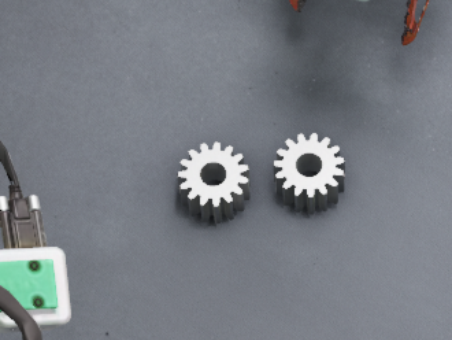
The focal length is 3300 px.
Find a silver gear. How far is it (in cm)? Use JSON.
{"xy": [192, 170], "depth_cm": 194.3}
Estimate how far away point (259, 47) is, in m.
2.004
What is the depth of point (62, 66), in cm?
199.4
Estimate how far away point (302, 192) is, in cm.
194.4
